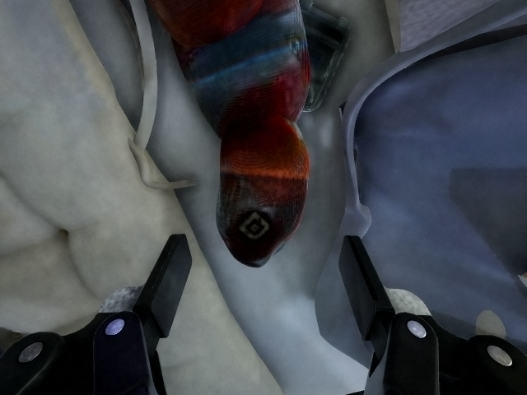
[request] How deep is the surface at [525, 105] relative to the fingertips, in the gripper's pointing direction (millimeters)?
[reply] About 9 mm.
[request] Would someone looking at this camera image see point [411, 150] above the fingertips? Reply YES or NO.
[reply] YES.
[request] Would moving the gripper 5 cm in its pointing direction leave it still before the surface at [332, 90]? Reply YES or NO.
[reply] YES.
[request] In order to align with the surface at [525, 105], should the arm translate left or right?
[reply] Right.
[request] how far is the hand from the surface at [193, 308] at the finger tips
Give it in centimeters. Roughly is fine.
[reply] About 9 cm.
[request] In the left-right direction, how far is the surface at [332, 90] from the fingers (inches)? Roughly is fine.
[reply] Right by 2 in.
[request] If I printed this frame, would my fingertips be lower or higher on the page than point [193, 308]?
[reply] Higher.
